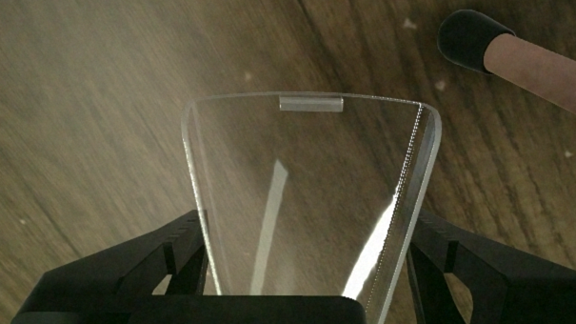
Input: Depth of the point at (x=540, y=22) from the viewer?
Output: 18.4 centimeters
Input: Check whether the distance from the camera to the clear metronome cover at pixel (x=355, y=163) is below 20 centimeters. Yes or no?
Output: yes
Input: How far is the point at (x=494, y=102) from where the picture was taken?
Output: 19.7 centimeters
